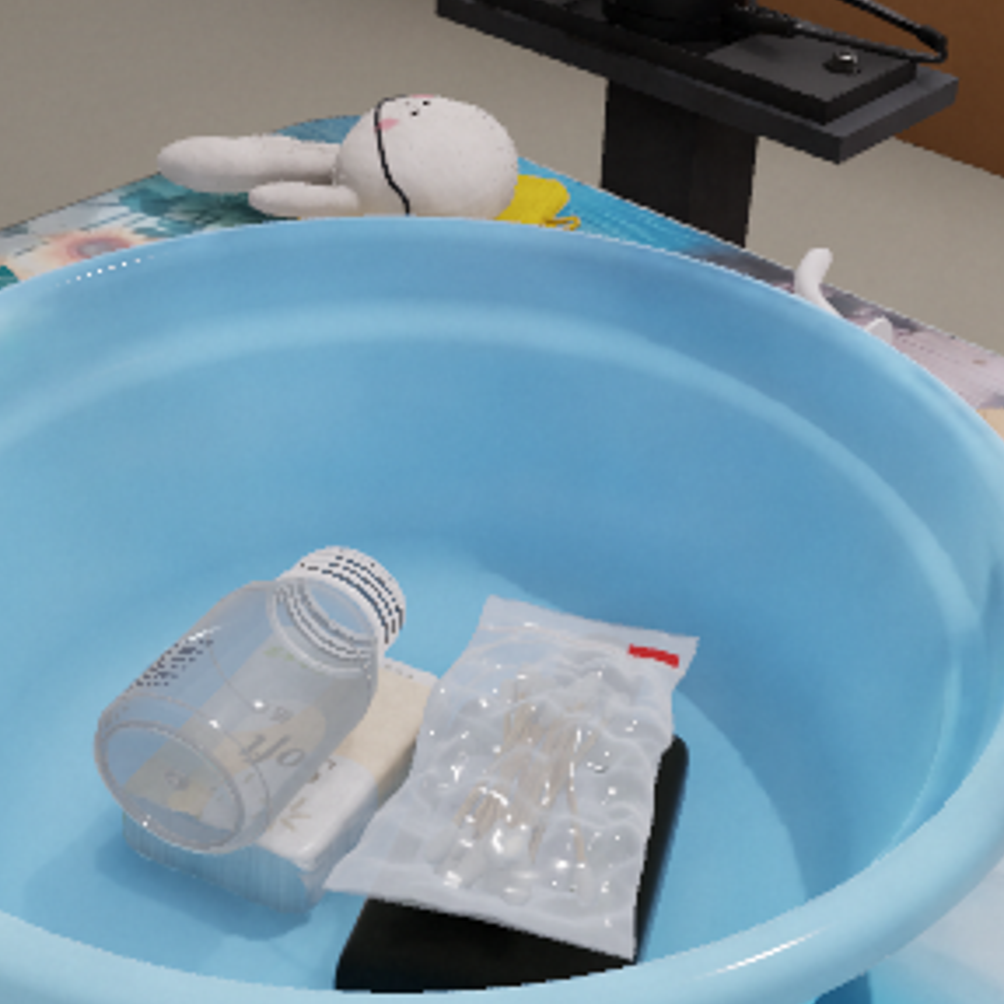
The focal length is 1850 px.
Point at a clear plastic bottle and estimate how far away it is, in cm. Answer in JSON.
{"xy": [281, 711], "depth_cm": 37.7}
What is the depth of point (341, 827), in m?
0.395
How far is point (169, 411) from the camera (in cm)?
44.7
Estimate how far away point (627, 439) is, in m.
0.469
